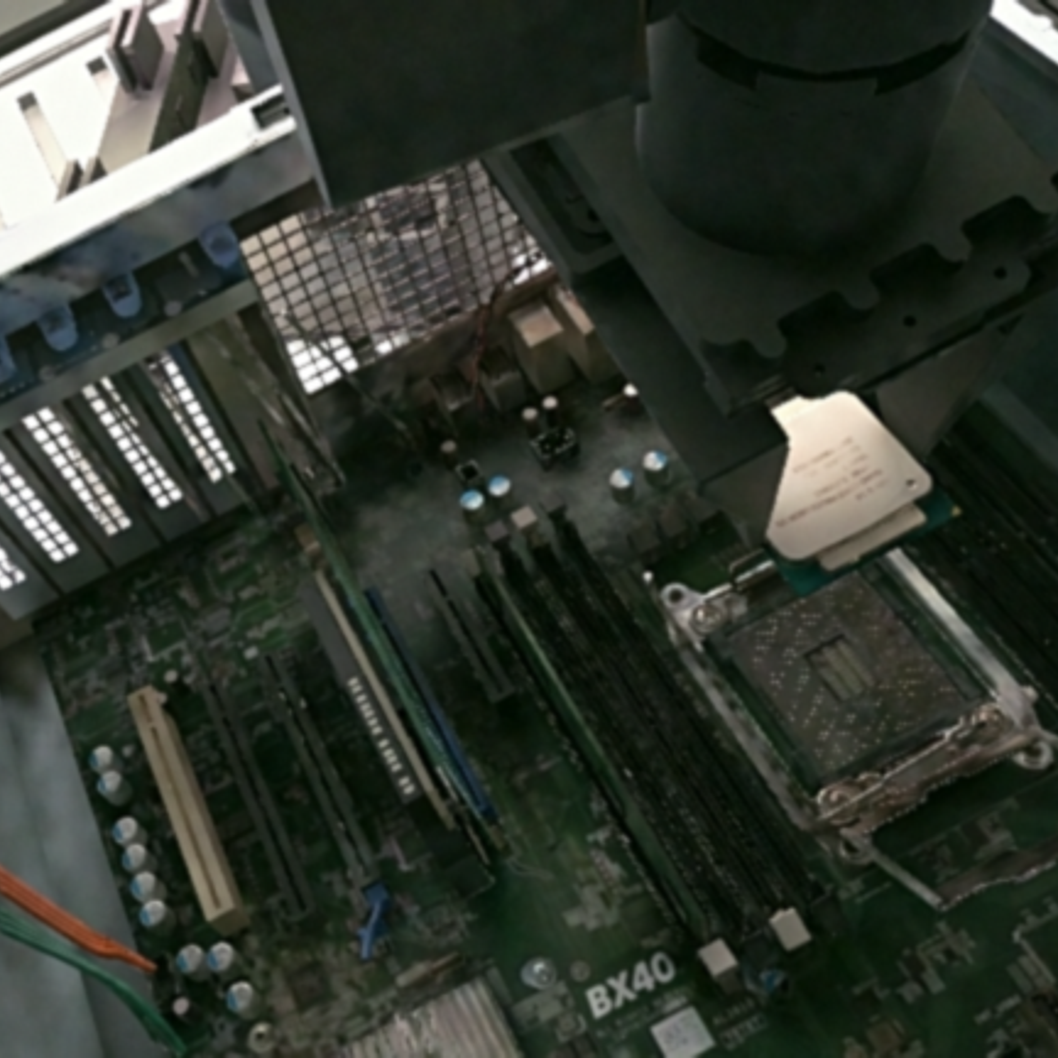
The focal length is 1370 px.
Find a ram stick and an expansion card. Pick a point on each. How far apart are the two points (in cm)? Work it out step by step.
Ram stick: pixel (569, 711), depth ≈ 39.4 cm
Expansion card: pixel (336, 628), depth ≈ 37.9 cm
Offset in the image plane ≈ 7.1 cm
Depth offset = 39.4 - 37.9 = 1.5 cm
Straight-line distance = √(offset in the image plane² + depth offset²) = √(7.1² + 1.5²) = 7.3 cm
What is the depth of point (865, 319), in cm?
26.5
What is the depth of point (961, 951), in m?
0.357
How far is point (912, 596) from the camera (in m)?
0.412
